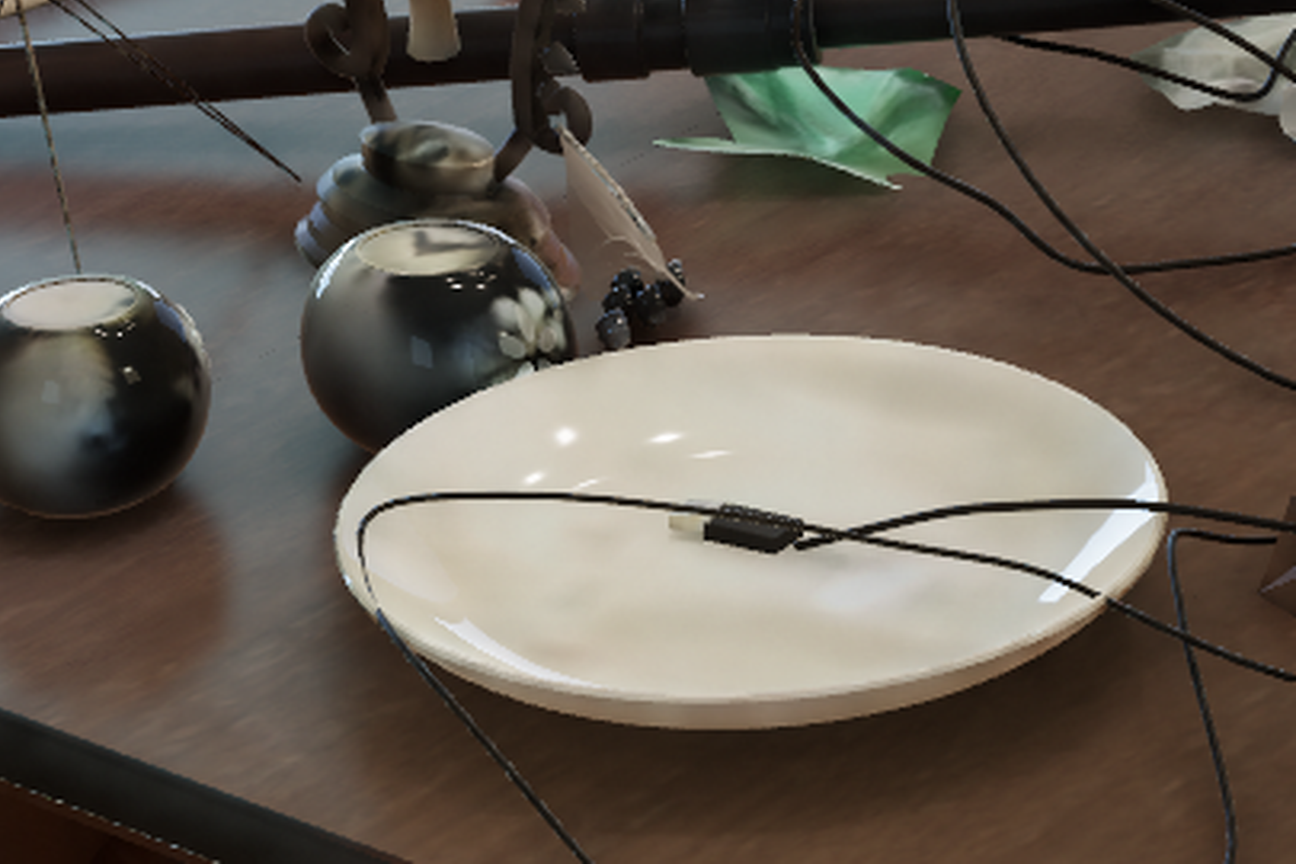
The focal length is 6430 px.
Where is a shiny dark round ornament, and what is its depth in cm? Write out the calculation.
Pixel: (110, 356)
Endpoints: (76, 275), (76, 517)
Span in pixels = 517 - 275 = 242 px
True span ~ 7.1 cm
Distance from the camera = focal length * true span / span in pixels = 6430 * 7.1 / 242 = 188.6 cm
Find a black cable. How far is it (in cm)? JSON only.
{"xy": [1176, 264], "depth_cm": 189.4}
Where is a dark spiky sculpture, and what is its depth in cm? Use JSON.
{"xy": [430, 158], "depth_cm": 193.5}
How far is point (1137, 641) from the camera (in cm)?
169.6
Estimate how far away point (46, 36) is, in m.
2.166
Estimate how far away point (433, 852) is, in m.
1.623
